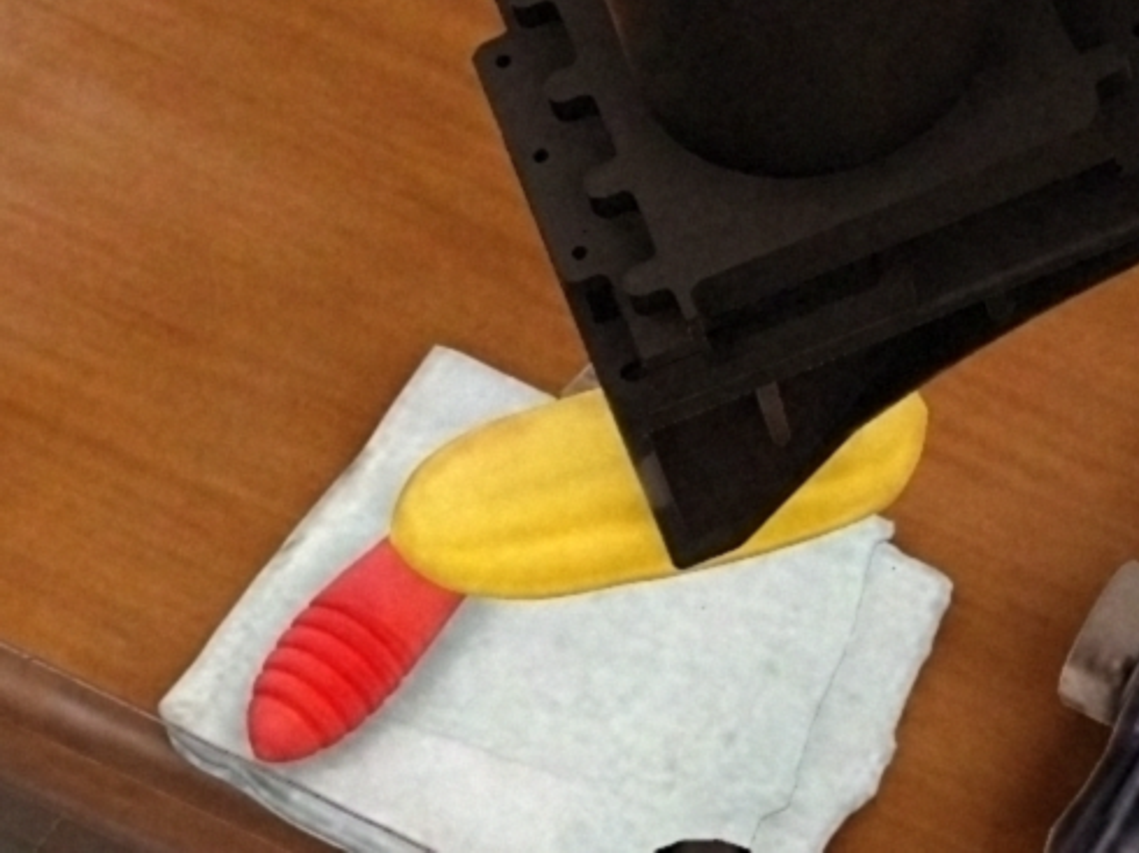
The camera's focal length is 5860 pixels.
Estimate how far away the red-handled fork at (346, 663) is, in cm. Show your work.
Real span ≈ 2.3 cm
Opposite edges: (292, 620), (386, 696)
Span in pixels = √((386 - 292)² + (696 - 620)²) = 121 px
Depth = focal length · real span / span in pixels = 5860 · 2.3 / 121 = 111.4 cm
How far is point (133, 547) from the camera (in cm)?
107.8
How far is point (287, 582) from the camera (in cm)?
106.7
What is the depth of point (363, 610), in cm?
104.4
